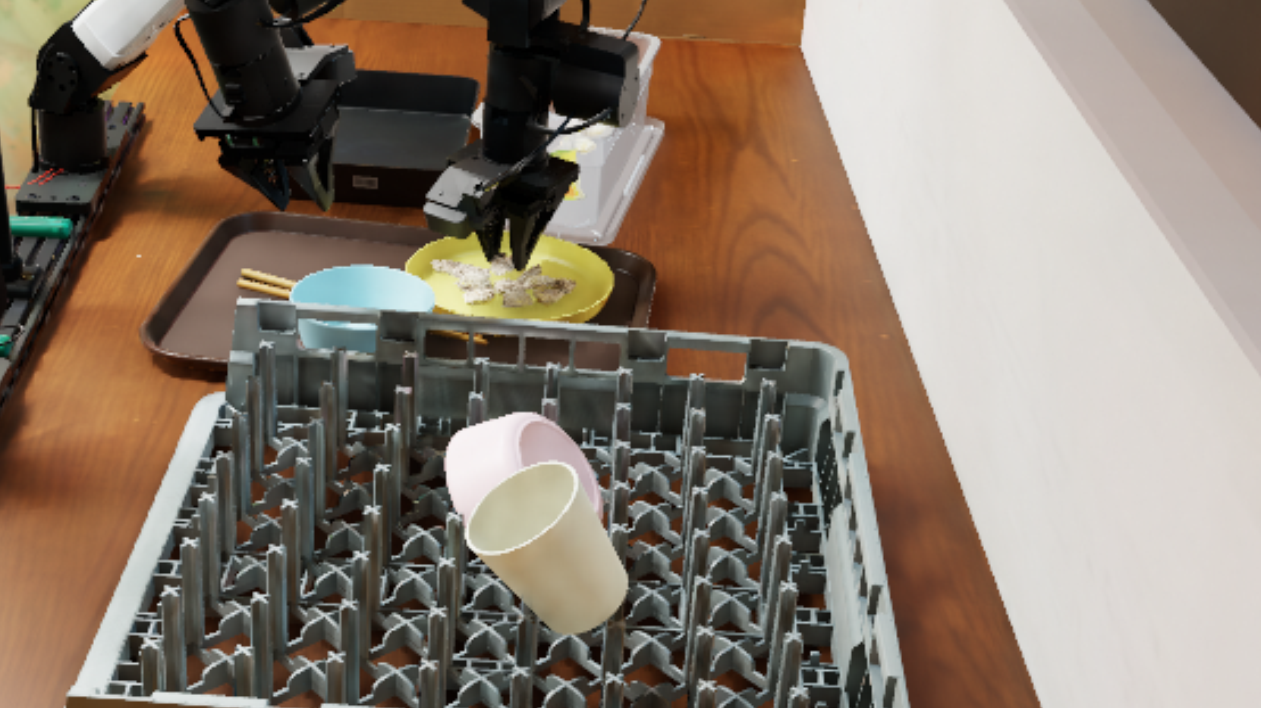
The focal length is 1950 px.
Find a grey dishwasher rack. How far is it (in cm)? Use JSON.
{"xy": [679, 422], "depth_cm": 151.4}
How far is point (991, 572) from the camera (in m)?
1.40
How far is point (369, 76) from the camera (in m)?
2.10
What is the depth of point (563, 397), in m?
1.49
